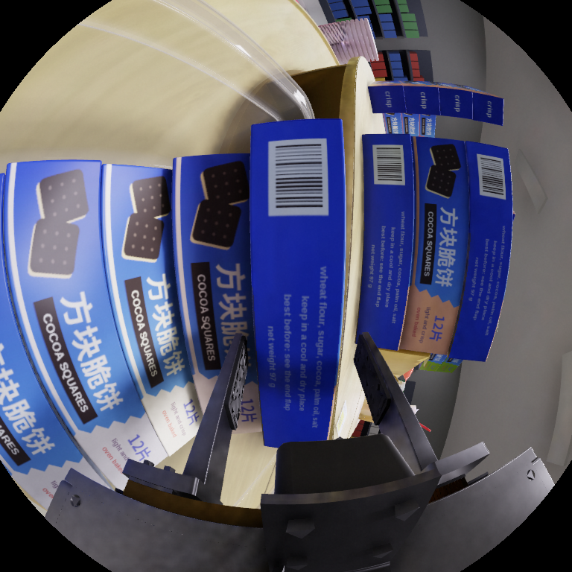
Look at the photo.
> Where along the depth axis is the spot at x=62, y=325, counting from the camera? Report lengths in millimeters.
74 millimeters
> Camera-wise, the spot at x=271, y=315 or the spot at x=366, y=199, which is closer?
the spot at x=271, y=315
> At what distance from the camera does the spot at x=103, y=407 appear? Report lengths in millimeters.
92 millimeters
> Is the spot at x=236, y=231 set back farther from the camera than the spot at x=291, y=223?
yep
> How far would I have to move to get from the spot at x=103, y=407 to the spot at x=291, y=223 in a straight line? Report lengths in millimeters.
149 millimeters
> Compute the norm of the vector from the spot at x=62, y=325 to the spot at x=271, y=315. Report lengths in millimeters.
111 millimeters
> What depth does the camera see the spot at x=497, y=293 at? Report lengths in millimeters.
149 millimeters
